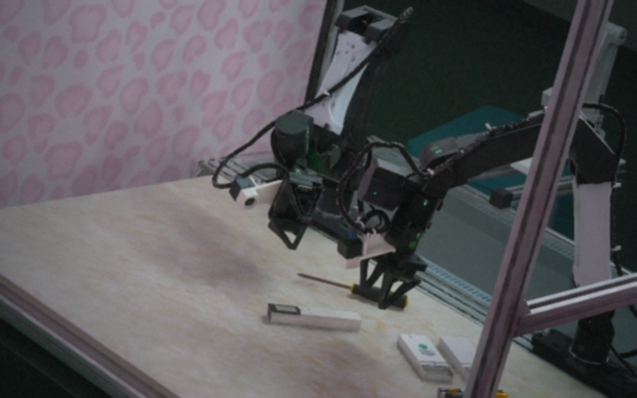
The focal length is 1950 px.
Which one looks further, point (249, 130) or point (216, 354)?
point (249, 130)

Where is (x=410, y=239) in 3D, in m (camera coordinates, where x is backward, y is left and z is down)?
(-3.165, -0.150, 0.066)

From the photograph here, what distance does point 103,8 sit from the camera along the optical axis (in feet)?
11.442

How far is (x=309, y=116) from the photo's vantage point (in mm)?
3397

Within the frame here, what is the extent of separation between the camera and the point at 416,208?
10.329ft

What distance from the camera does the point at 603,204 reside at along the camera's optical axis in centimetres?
318.0

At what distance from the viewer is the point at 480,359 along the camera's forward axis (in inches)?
96.87

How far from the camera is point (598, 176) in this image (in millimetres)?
3138

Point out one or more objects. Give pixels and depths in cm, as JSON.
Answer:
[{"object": "black screwdriver", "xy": [374, 295], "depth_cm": 338.3}, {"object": "narrow white remote control", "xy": [293, 312], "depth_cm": 322.5}]

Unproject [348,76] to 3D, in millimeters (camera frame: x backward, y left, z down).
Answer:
(-3445, -54, -218)

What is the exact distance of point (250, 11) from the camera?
377.8 centimetres

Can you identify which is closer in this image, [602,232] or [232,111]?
[602,232]

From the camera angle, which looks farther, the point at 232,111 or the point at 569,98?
the point at 232,111

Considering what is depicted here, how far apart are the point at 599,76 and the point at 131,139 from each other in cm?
107.4

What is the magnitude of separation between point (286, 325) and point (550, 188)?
0.934m

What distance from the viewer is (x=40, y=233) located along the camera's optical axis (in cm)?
333.9

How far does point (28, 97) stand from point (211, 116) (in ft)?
1.608

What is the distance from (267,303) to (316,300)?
101mm
